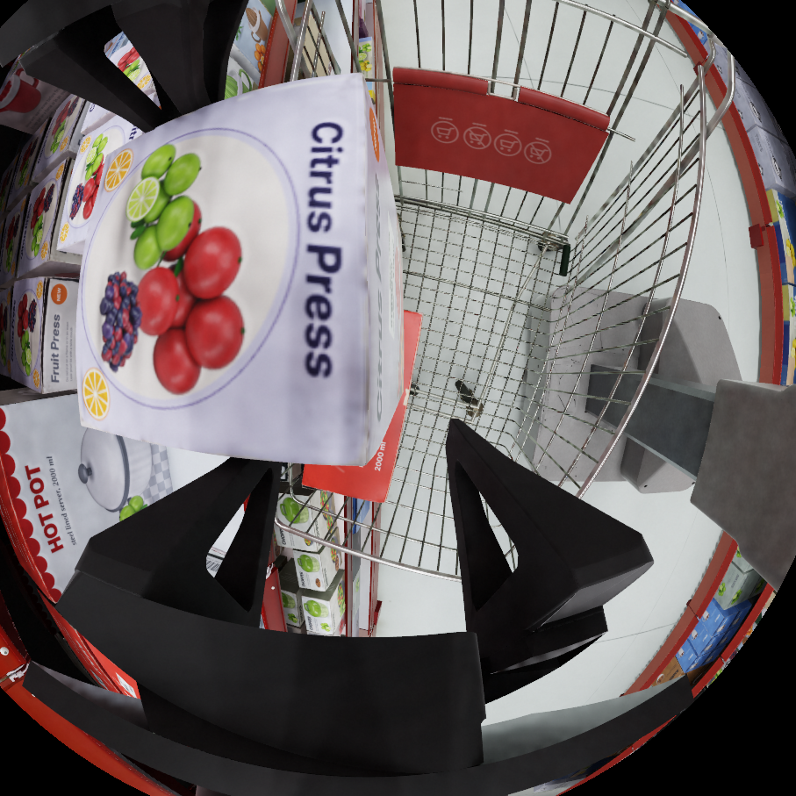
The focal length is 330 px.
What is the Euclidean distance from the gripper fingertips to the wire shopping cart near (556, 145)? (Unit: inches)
Estimated at 16.8 inches.

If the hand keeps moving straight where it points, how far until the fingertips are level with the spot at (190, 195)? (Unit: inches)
Around 0.3 inches to go.

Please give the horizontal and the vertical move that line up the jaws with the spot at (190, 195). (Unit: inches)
2.0 inches to the left and 3.2 inches up.

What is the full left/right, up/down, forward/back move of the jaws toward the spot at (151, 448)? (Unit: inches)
Go 10.3 inches to the left, 7.7 inches down and 6.1 inches forward.

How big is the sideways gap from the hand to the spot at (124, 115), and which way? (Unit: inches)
3.2 inches to the left, roughly.

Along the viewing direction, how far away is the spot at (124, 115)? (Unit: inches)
The camera is 2.9 inches from the spot at (124, 115).

